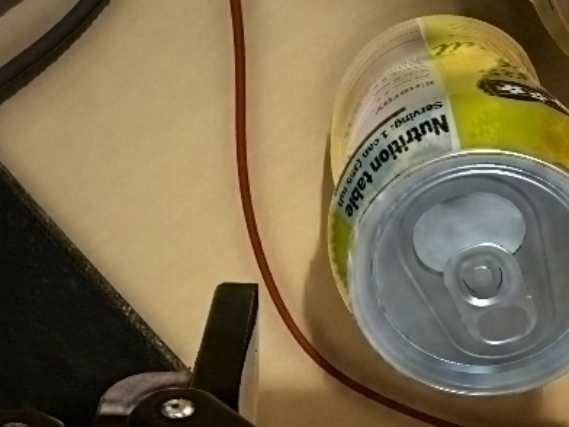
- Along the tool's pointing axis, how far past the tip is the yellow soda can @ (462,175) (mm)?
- 17 mm in the pointing direction.
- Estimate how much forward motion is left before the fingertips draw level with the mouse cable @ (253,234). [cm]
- 13.0 cm in the pointing direction.
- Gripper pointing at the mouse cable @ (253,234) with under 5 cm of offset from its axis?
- No
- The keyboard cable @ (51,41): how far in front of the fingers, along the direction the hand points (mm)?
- Approximately 127 mm.
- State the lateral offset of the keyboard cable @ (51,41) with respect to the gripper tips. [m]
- 0.112 m left or so.
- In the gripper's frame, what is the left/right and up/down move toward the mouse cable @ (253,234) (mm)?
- Move 56 mm left and 38 mm down.
